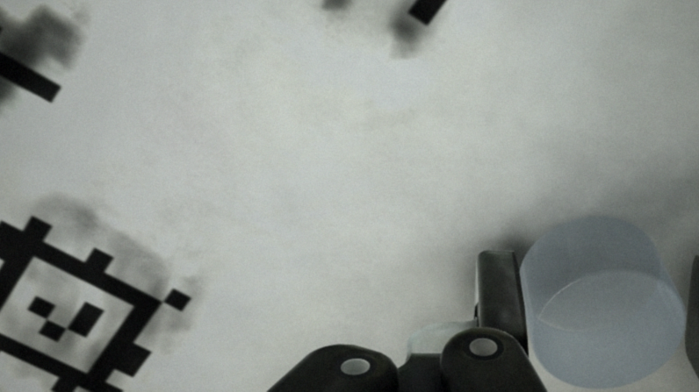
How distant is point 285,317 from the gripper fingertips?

Around 65 mm

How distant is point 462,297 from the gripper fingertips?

Around 28 mm

